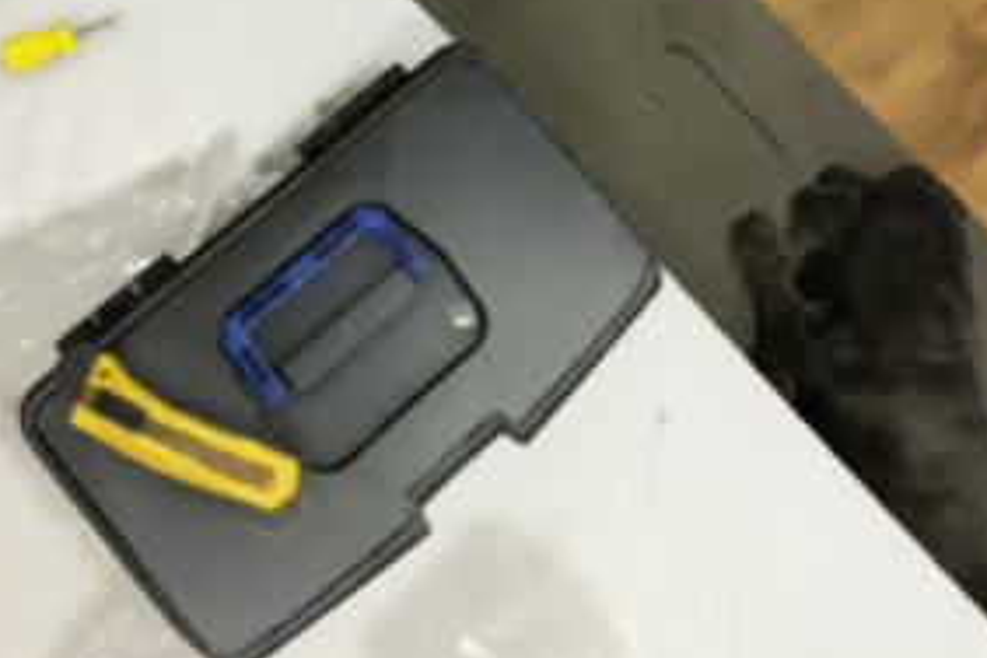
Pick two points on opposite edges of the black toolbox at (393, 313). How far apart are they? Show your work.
Actual size ≈ 34.5 cm
Opposite edges: (109, 547), (580, 161)
Apparent size = √((580 - 109)² + (547 - 161)²) = 609 px
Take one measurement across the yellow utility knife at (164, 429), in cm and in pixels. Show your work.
Actual size ≈ 14.6 cm
Opposite edges: (52, 367), (290, 500)
Apparent size = √((290 - 52)² + (500 - 367)²) = 273 px
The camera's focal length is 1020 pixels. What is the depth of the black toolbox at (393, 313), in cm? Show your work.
Depth = focal length · actual size / apparent size = 1020 · 34.5 / 609 = 57.8 cm
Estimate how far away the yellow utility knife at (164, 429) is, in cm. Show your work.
Depth = focal length · actual size / apparent size = 1020 · 14.6 / 273 = 54.5 cm
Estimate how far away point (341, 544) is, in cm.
56.1
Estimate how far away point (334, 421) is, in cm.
58.5
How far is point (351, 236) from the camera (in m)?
0.589
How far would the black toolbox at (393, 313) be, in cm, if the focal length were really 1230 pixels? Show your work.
Depth = focal length · actual size / apparent size = 1230 · 34.5 / 609 = 69.7 cm
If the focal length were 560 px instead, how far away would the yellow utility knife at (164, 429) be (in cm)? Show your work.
Depth = focal length · actual size / apparent size = 560 · 14.6 / 273 = 29.9 cm
